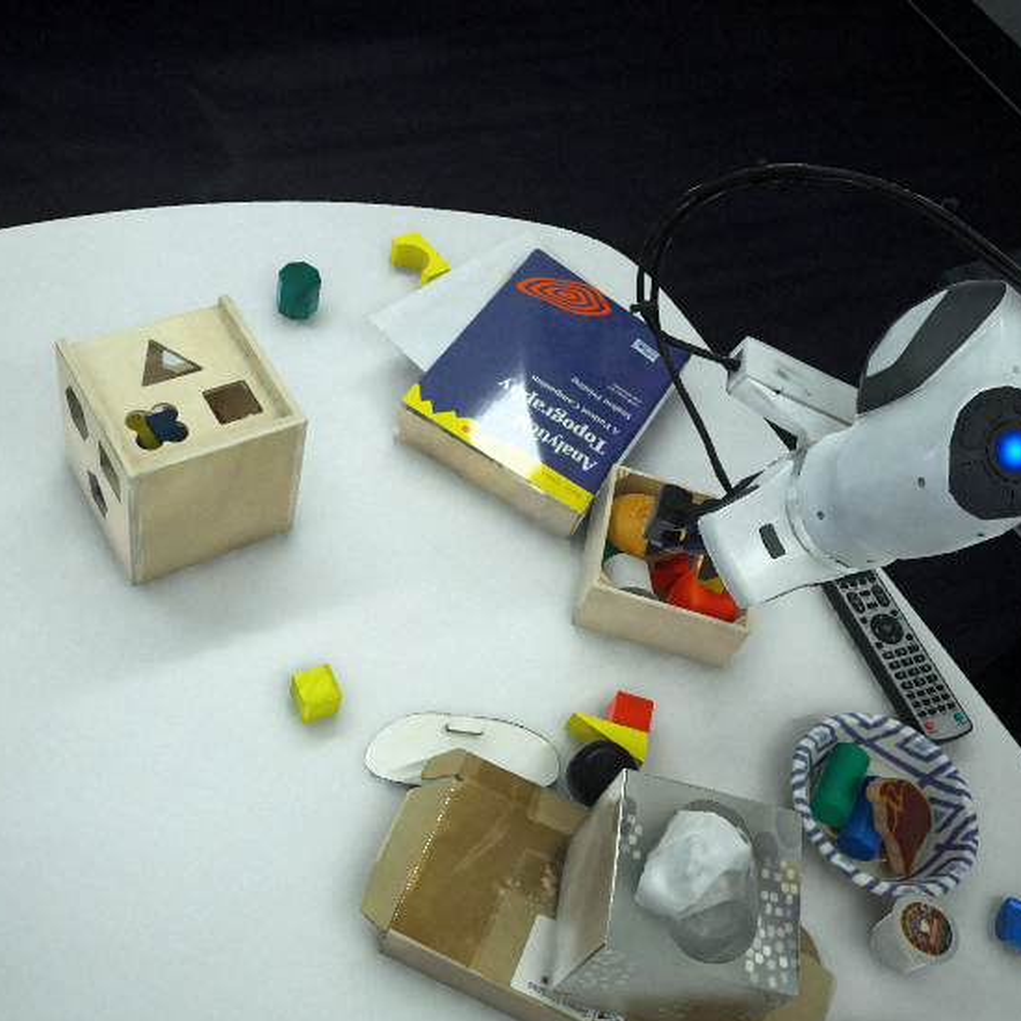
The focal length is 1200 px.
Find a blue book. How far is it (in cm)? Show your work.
Pixel: (546, 420)
Edges: (456, 336), (627, 454)
Span in the image = √((627 - 456)² + (454 - 336)²) = 208 px
True span ≈ 18.7 cm
Distance from the camera = focal length × true span / span in the image = 1200 × 18.7 / 208 = 107.9 cm
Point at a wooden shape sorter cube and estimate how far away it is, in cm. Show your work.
Pixel: (214, 400)
Edges: (145, 323), (228, 553)
Span in the image = √((228 - 145)² + (553 - 323)²) = 245 px
True span ≈ 18.9 cm
Distance from the camera = focal length × true span / span in the image = 1200 × 18.9 / 245 = 92.6 cm
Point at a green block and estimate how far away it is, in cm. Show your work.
Pixel: (845, 758)
Edges: (823, 823), (855, 744)
Span in the image = √((855 - 823)² + (823 - 744)²) = 85 px
True span ≈ 6.7 cm
Distance from the camera = focal length × true span / span in the image = 1200 × 6.7 / 85 = 94.6 cm
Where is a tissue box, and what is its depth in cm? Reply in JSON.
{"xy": [695, 919], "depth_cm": 68.1}
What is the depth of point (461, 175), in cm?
249.8
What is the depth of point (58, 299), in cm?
109.2
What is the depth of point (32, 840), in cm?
81.1
